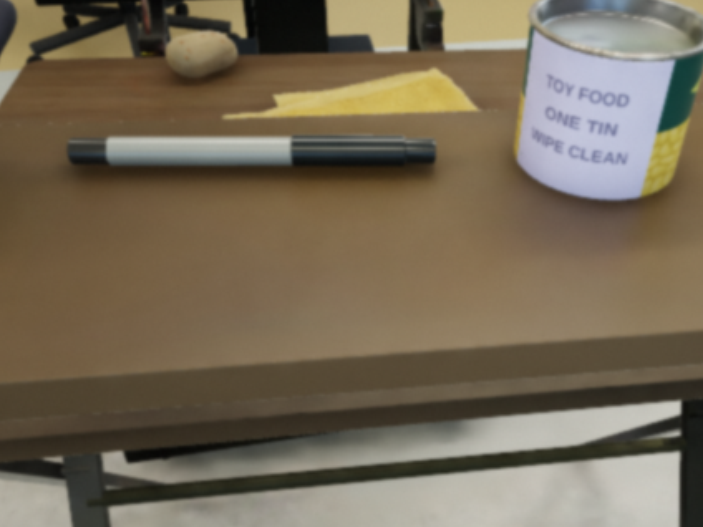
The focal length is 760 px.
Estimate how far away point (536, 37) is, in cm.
26.7
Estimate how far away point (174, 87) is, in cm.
64.4
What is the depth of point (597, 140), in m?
0.268
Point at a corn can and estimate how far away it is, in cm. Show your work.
Location: (629, 80)
Opposite edges: (522, 86), (692, 104)
Apparent size = √((692 - 522)² + (104 - 86)²) = 171 px
True size ≈ 6.0 cm
Distance = focal length × true size / apparent size = 760 × 6.0 / 171 = 26.7 cm
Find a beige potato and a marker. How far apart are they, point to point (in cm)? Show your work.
Beige potato: at (206, 58), depth ≈ 64.3 cm
Marker: at (116, 146), depth ≈ 28.0 cm
Gap across the image ≈ 16.0 cm
Depth gap = 64.3 - 28.0 = 36.3 cm
Straight-line distance = √(gap across the image² + depth gap²) = √(16.0² + 36.3²) = 39.7 cm
